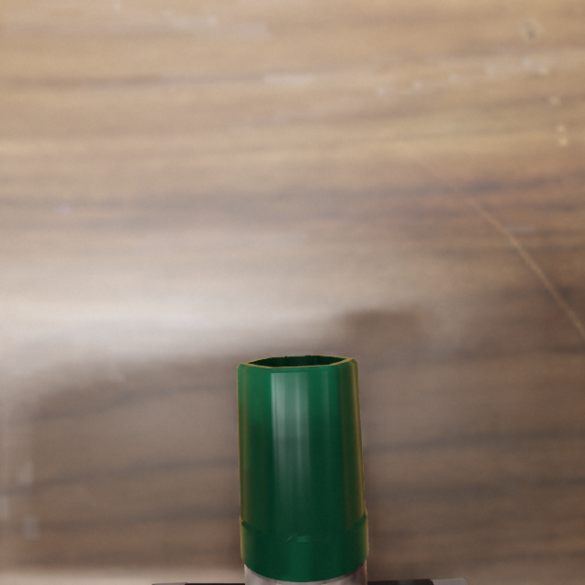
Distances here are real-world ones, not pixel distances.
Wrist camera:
* **point-to-point distance the spot at pixel [336, 132]–the spot at pixel [527, 5]:** 2 in.
* **the spot at pixel [527, 5] distance from viewpoint:** 4 in.
* **camera depth of the spot at pixel [229, 24]:** 4 in.
* **the spot at pixel [479, 313] depth:** 4 in.
* **the spot at pixel [336, 132] range from camera:** 4 in.
* **estimated depth of the spot at pixel [369, 51]:** 4 in.
